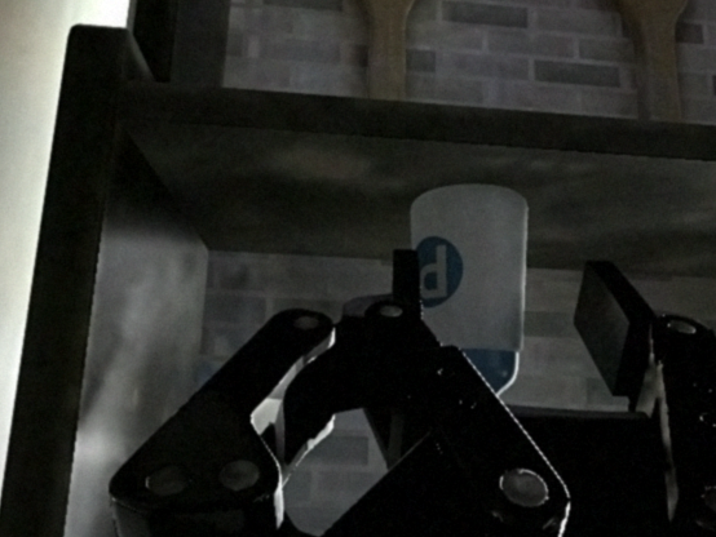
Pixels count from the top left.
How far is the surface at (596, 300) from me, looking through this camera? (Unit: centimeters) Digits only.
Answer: 15.5
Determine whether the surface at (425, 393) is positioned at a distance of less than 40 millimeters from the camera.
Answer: No
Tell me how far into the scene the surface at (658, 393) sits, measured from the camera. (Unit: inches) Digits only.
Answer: 4.0
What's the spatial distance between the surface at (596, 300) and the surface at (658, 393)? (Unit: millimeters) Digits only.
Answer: 57
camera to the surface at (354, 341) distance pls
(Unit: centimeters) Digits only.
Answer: 12.3
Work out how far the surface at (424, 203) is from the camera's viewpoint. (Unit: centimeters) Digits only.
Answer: 16.5
